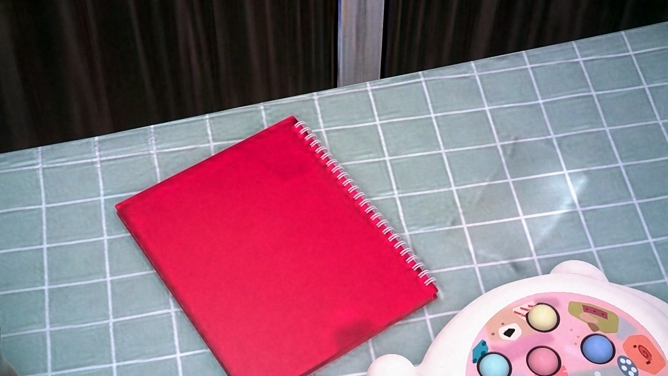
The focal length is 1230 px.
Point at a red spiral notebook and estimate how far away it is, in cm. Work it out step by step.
Pixel: (223, 219)
Opposite edges: (185, 314), (362, 192)
Apparent size = √((362 - 185)² + (314 - 192)²) = 215 px
Real size ≈ 17.5 cm
Distance = focal length × real size / apparent size = 1230 × 17.5 / 215 = 100.1 cm
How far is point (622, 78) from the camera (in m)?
1.080
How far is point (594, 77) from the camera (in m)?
1.080
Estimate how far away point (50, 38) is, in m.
1.370
